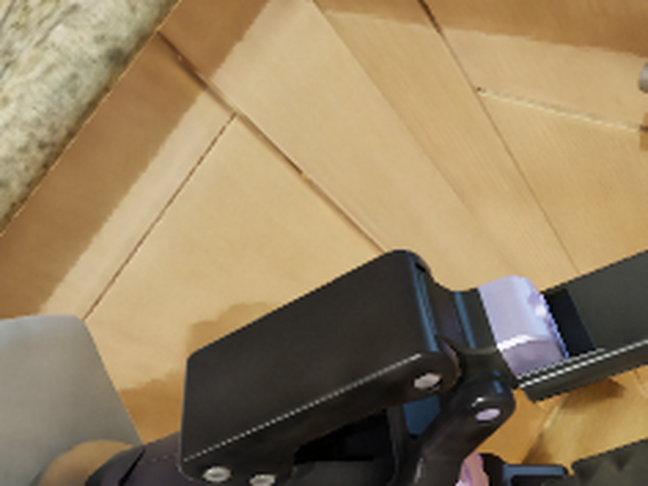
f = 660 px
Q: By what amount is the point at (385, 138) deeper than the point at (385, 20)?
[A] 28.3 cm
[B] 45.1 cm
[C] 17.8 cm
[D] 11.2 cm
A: D
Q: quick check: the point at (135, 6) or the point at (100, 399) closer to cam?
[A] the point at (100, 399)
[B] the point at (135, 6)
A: A
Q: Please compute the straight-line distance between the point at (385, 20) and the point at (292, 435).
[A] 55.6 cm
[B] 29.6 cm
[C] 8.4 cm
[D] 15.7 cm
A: B
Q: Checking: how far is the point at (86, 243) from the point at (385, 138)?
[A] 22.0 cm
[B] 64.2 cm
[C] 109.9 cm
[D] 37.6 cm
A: A
